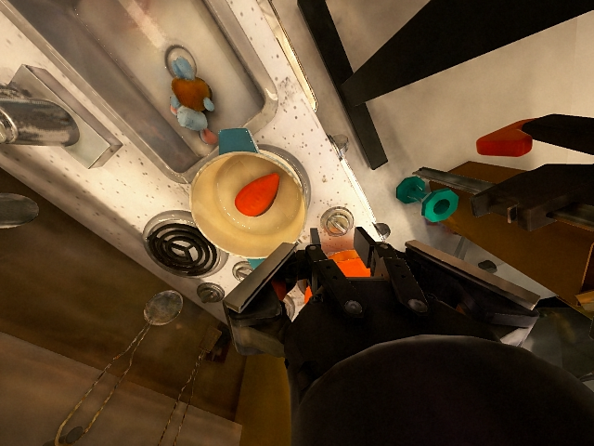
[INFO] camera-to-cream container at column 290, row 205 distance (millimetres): 246
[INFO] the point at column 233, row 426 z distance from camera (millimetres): 292
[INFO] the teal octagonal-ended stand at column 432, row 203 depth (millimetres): 672
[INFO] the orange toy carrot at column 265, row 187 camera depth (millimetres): 217
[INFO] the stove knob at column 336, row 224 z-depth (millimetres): 264
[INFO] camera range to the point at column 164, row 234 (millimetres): 268
